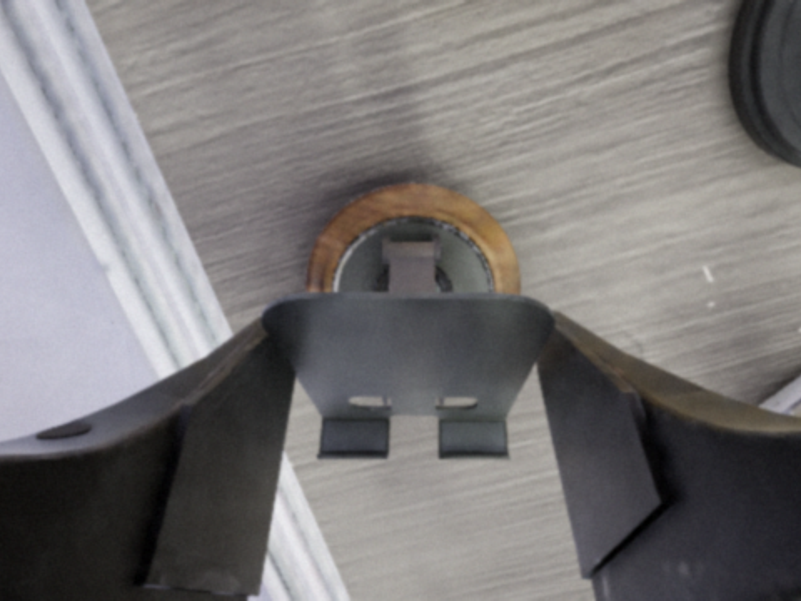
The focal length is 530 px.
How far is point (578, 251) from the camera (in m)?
0.26
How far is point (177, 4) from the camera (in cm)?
21.5
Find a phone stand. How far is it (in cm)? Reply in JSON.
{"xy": [414, 271], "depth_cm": 20.3}
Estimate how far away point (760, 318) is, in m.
0.28
